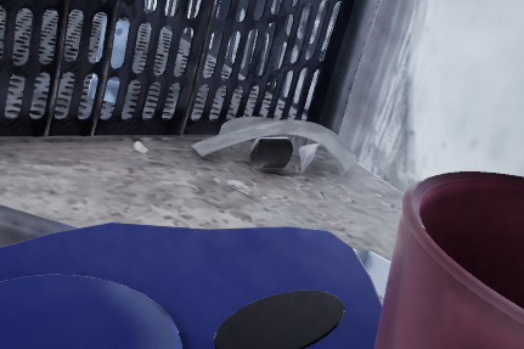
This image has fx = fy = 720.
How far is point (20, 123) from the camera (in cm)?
45.3
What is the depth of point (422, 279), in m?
0.12
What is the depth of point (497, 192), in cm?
16.7
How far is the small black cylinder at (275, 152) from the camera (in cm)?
51.4
